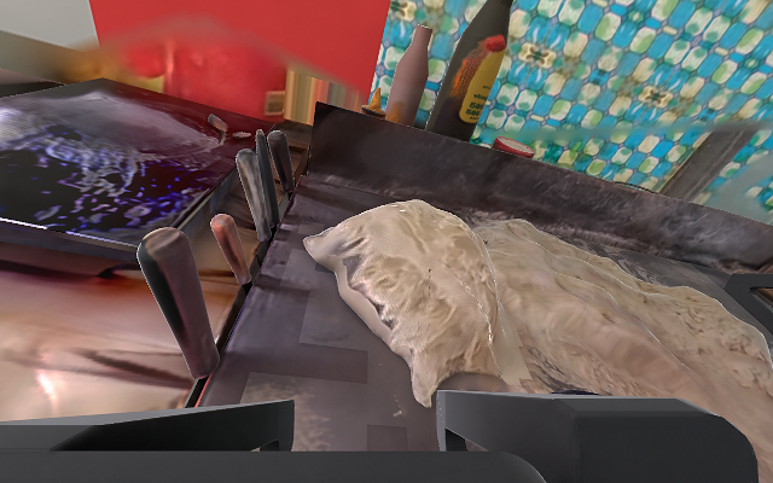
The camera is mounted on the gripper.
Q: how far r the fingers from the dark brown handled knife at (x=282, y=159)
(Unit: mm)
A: 395 mm
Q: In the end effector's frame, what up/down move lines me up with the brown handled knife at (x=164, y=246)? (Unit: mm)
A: 62 mm up
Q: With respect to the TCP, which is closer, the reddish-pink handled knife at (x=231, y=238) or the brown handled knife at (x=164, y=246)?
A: The brown handled knife
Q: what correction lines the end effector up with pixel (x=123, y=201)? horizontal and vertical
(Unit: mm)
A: 247 mm left, 111 mm up
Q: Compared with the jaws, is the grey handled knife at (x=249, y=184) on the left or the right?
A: Left
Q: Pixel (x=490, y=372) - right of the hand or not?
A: Yes
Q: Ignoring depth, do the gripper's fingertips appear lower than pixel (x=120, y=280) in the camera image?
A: Yes
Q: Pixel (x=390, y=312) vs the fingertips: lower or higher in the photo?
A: Higher
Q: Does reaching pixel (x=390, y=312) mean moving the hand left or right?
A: Right
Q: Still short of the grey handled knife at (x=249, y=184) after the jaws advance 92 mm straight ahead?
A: Yes
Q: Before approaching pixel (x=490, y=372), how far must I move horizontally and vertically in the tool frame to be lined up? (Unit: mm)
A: 110 mm right, 57 mm down
